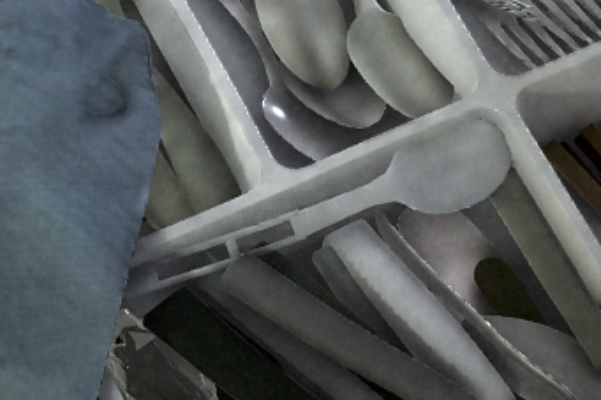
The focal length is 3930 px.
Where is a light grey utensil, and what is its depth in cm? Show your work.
Location: (383, 277)
Edge pixels: (397, 336), (440, 301)
Span in the image = √((440 - 397)² + (336 - 301)²) = 55 px
Real span ≈ 2.1 cm
Depth = focal length × real span / span in the image = 3930 × 2.1 / 55 = 150.1 cm
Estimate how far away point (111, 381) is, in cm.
144.9
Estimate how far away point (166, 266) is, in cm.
149.1
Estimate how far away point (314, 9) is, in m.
1.55
